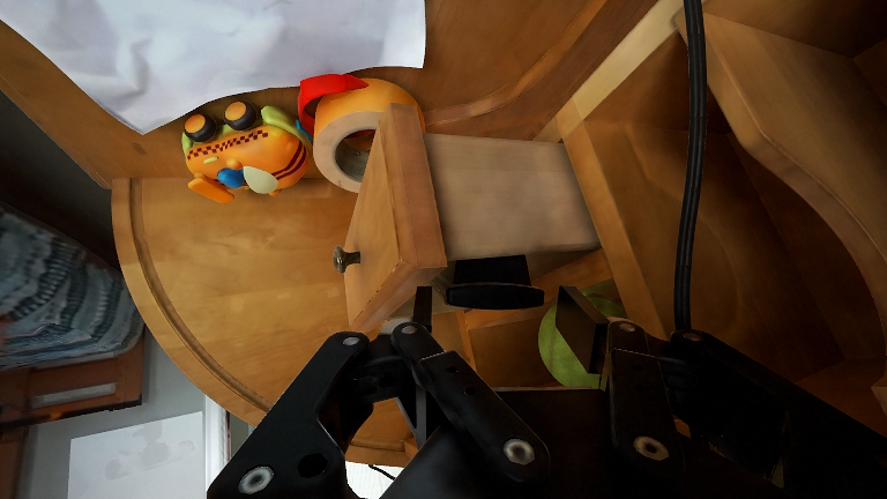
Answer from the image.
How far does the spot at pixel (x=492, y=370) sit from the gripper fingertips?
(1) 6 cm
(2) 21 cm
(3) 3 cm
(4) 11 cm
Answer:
2
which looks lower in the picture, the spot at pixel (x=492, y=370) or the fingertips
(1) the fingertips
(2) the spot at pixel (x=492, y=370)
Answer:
2
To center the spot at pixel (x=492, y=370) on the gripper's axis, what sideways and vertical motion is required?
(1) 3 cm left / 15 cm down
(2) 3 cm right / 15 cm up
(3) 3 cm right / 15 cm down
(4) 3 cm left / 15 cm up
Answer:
3
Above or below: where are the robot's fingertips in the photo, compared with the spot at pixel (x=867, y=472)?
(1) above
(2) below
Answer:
1
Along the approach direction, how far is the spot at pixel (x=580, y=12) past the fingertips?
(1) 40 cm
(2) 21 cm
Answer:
2
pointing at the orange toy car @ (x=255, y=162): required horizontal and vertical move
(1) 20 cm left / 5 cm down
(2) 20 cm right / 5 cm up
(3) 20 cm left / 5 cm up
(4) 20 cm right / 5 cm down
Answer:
3
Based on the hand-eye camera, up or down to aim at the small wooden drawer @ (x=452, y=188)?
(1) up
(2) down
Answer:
1
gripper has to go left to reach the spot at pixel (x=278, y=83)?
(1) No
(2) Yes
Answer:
2
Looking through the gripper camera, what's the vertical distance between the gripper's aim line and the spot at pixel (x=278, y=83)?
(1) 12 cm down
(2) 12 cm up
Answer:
2
